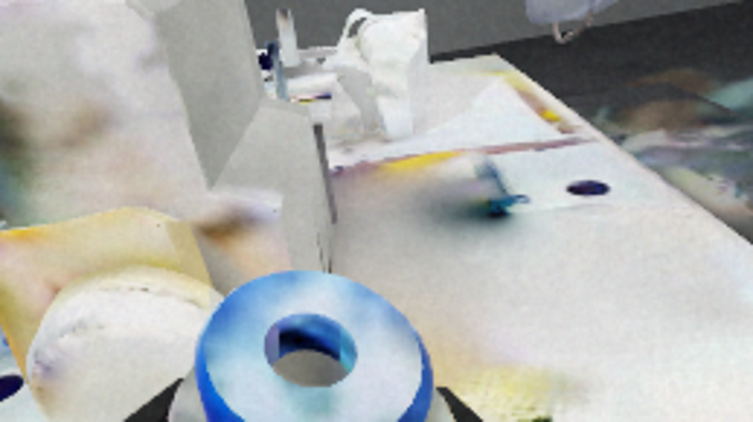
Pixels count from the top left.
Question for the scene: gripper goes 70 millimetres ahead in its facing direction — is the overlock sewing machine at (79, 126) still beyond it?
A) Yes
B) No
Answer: A
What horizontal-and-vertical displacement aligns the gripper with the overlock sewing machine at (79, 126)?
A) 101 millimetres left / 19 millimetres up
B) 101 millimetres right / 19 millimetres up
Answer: A
